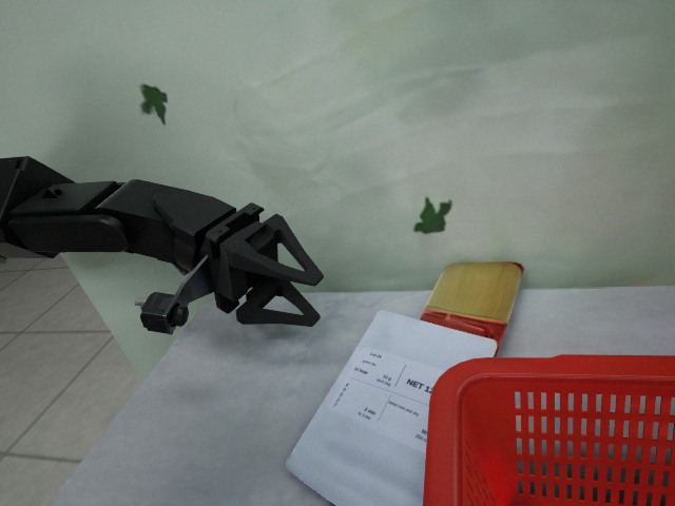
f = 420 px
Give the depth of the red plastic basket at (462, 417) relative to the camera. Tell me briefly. Roughly 9.2 inches from the viewpoint.
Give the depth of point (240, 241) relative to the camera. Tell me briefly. Roughly 14.3 inches from the viewpoint.
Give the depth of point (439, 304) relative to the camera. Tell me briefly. Roughly 17.3 inches from the viewpoint.
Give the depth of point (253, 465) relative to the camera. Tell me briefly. Roughly 13.9 inches from the viewpoint.
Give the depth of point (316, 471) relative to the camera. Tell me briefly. Roughly 12.8 inches from the viewpoint.
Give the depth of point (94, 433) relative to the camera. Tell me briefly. Roughly 55.7 inches from the viewpoint.
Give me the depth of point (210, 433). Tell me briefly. Approximately 15.3 inches.
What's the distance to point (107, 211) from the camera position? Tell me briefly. Maybe 16.5 inches.
